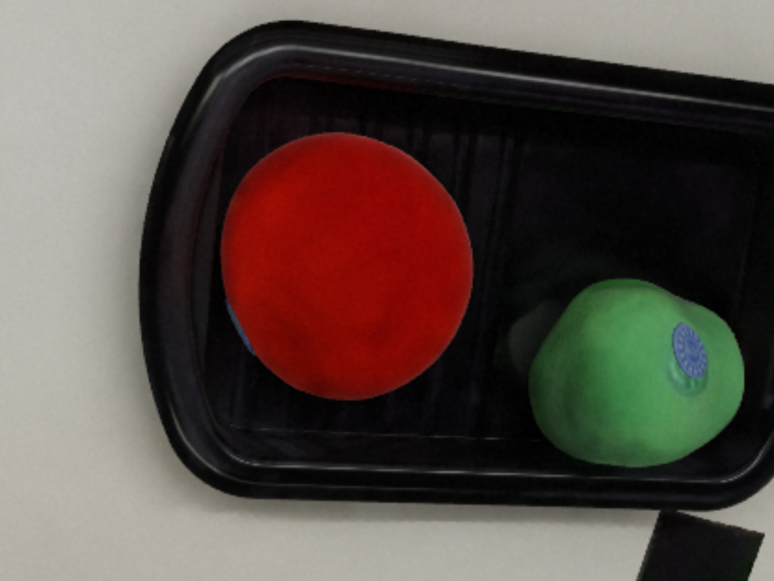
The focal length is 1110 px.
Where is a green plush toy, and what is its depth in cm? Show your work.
Pixel: (611, 401)
Opposite edges: (545, 339), (729, 421)
Span in the image = √((729 − 545)² + (421 − 339)²) = 201 px
Actual span ≈ 6.8 cm
Depth = focal length × actual span ÷ span in the image = 1110 × 6.8 ÷ 201 = 37.6 cm
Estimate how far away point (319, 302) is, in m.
0.317
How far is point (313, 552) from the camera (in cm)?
41.2
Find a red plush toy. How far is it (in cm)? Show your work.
Pixel: (317, 280)
Opposite edges: (346, 134), (346, 399)
Span in the image = 399 − 134 = 265 px
Actual span ≈ 8.0 cm
Depth = focal length × actual span ÷ span in the image = 1110 × 8.0 ÷ 265 = 33.5 cm
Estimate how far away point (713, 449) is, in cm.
42.6
